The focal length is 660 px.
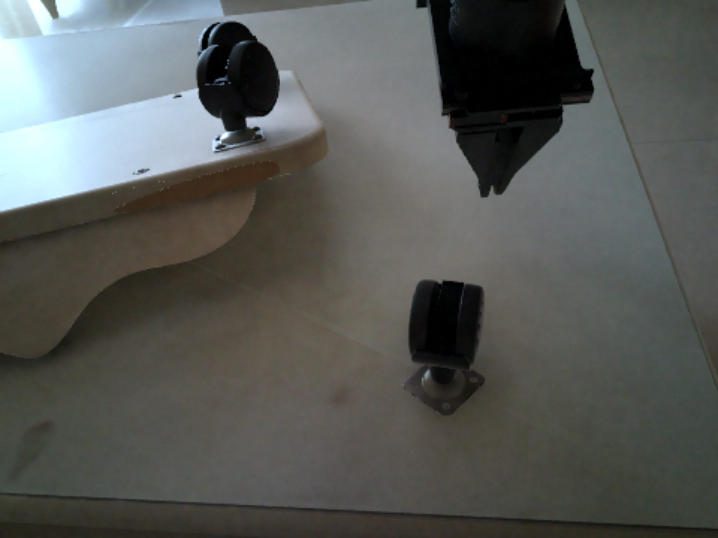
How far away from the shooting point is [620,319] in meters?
0.380

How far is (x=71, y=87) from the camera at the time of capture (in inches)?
29.73

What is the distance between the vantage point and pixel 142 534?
1.363ft

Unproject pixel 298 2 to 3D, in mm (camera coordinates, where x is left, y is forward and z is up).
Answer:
(198, 2134, 871)

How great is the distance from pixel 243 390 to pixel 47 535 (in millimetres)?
188

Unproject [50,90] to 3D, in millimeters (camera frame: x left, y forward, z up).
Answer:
(361, 757, 209)

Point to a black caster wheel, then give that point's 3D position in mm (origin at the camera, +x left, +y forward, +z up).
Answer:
(442, 341), at (-42, 334, -37)

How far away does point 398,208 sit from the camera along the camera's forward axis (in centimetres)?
48.9

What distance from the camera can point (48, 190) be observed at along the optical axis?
39.4cm

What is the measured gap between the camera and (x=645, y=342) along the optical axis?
0.364 m

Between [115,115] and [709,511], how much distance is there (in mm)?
538

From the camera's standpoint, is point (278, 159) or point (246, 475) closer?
point (246, 475)

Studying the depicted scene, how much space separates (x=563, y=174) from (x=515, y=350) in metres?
0.179

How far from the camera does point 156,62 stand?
0.776 m

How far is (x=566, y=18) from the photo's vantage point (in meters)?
0.361

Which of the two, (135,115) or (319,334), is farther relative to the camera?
(135,115)

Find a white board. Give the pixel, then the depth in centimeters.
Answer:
[162,199], 38.0 centimeters

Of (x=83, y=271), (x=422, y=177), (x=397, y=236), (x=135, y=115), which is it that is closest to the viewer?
(x=83, y=271)

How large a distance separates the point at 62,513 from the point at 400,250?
0.258 m
